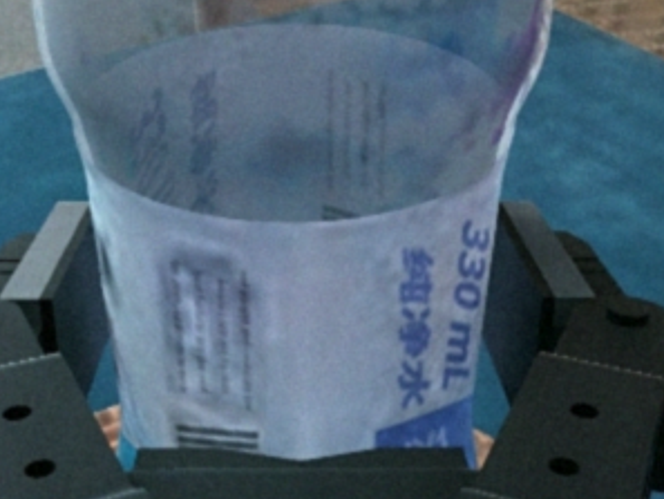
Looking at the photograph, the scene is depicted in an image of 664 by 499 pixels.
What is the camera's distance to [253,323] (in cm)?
11.3

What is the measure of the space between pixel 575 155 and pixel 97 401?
0.204 metres

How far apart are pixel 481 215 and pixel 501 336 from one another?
3.0 cm

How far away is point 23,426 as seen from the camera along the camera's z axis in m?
0.082

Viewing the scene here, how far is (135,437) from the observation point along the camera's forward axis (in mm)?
140

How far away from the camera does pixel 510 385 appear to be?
0.451 ft

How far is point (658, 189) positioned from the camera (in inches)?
13.71

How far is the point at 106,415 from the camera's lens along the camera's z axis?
0.239 meters

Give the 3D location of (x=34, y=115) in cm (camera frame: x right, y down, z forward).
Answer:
(-11.8, -5.3, 38.2)

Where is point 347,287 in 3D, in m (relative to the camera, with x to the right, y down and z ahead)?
(0.002, 0.004, 0.111)

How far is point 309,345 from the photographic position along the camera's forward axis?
11.4 centimetres

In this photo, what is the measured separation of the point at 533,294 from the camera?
0.125 metres

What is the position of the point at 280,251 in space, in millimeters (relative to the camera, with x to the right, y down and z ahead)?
(-6, 0, 107)

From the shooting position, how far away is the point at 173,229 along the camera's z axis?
0.356 feet
